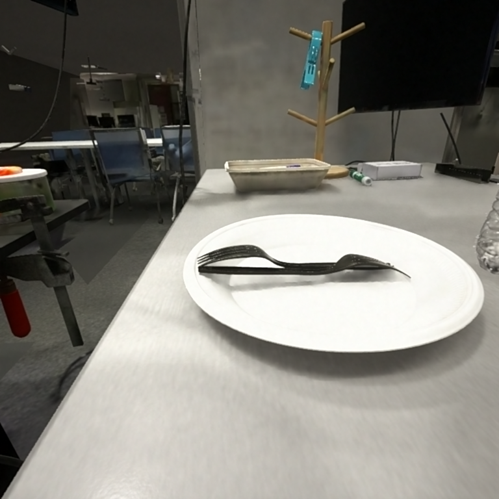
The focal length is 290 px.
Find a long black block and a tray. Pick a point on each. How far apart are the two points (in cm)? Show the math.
Long black block: at (483, 173), depth ≈ 64.8 cm
Tray: at (280, 177), depth ≈ 58.4 cm
Difference across the image ≈ 46.8 cm
Depth difference = 64.8 - 58.4 = 6.4 cm
Distance = √(difference across the image² + depth difference²) = √(46.8² + 6.4²) = 47.2 cm
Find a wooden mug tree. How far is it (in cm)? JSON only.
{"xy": [327, 30], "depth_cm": 66.8}
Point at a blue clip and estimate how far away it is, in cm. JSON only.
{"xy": [314, 45], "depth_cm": 67.7}
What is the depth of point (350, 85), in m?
1.091
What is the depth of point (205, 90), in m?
1.350
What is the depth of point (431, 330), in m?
0.148
